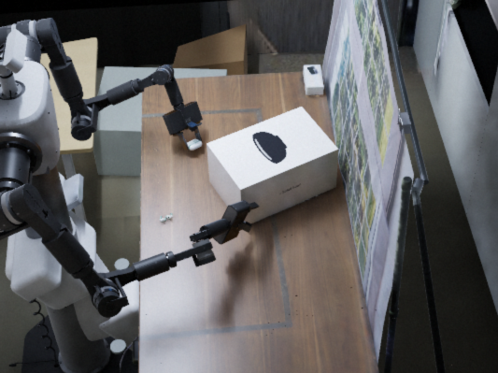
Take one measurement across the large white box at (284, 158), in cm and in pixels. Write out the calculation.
Actual size ≈ 45.7 cm
Edges: (215, 189), (330, 139)
Apparent size = sqrt((330 - 215)^2 + (189 - 139)^2) = 125 px
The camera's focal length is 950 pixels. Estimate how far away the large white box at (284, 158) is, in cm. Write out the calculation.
Depth = focal length * actual size / apparent size = 950 * 45.7 / 125 = 347.3 cm
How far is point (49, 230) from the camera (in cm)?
271.2
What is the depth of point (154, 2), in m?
1.680
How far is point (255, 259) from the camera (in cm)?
327.0
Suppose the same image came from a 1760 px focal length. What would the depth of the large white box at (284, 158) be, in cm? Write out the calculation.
Depth = focal length * actual size / apparent size = 1760 * 45.7 / 125 = 643.5 cm
